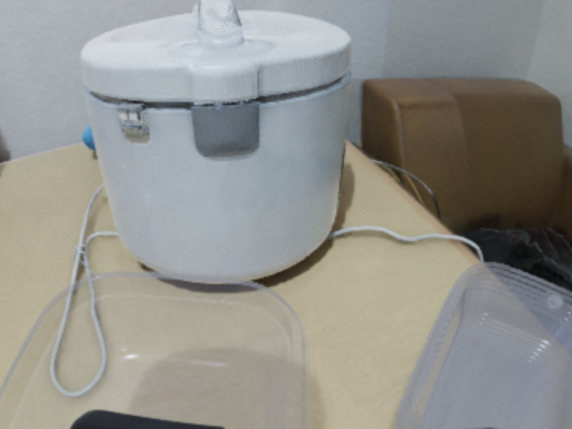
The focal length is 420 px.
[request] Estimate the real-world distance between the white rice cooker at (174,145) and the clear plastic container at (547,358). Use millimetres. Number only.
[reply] 370
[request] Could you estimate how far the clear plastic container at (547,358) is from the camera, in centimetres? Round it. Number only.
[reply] 31
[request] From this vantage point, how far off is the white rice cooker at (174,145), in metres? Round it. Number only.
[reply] 0.31
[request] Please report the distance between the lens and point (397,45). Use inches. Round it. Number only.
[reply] 35
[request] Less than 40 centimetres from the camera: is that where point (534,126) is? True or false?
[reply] false
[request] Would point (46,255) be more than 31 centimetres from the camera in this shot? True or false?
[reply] true
